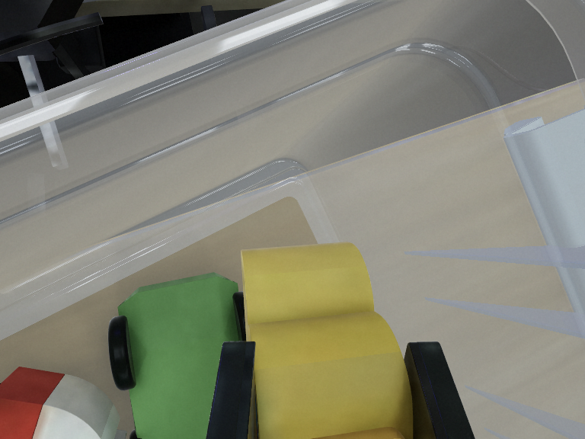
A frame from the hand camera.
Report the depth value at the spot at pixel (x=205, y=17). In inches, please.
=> Roughly 8.2 in
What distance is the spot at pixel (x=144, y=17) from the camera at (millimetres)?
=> Roughly 843 mm
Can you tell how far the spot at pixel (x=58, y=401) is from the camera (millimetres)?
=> Roughly 158 mm
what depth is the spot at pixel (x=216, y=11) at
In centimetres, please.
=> Roughly 99.9 cm
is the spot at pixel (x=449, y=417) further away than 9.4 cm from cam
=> No
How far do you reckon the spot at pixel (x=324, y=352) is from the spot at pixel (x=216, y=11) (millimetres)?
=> Roughly 1082 mm
